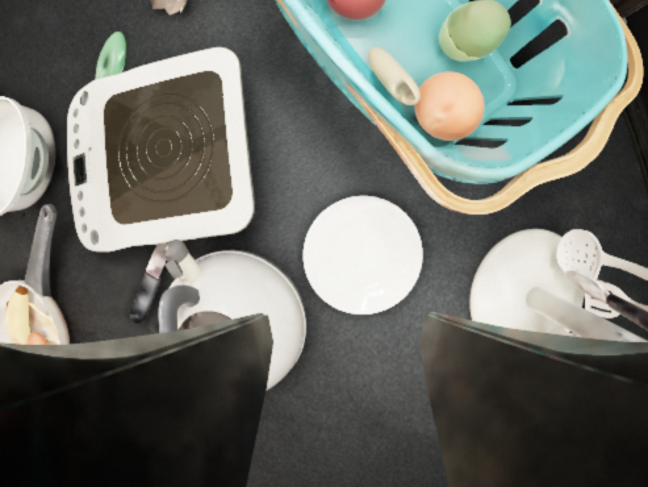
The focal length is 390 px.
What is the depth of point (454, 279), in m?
0.333
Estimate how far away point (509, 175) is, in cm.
19.9
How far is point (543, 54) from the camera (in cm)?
26.3
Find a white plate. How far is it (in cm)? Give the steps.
Location: (345, 246)
Edge pixels: (303, 255), (423, 255)
Span in pixels = 423 − 303 = 120 px
Actual span ≈ 9.8 cm
Depth = focal length × actual span / span in pixels = 390 × 9.8 / 120 = 31.9 cm
